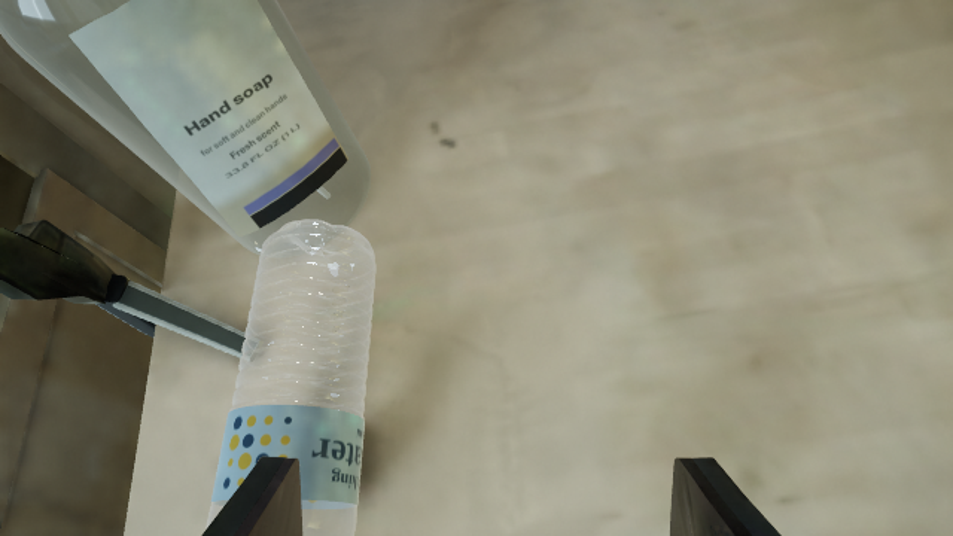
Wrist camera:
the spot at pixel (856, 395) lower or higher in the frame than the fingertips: higher
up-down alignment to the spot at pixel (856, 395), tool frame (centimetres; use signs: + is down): 3.5
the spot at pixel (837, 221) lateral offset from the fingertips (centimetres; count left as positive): -18.6
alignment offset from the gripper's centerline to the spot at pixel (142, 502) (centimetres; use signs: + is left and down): 17.5, 10.3
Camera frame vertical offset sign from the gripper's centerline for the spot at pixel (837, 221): up
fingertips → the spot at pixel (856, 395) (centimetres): 22.0
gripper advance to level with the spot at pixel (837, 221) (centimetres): 18.4
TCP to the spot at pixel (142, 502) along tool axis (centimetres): 15.8
